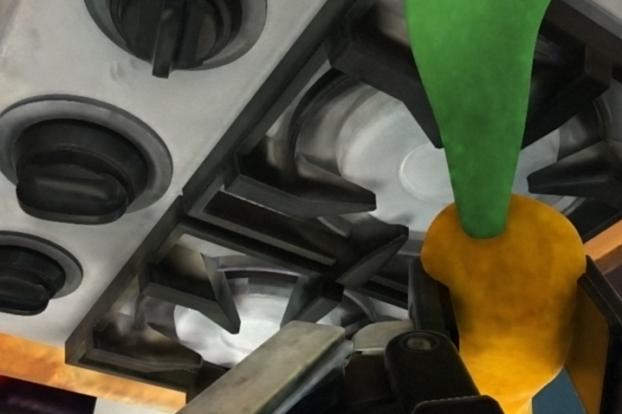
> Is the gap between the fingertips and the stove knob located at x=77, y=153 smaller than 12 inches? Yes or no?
Yes
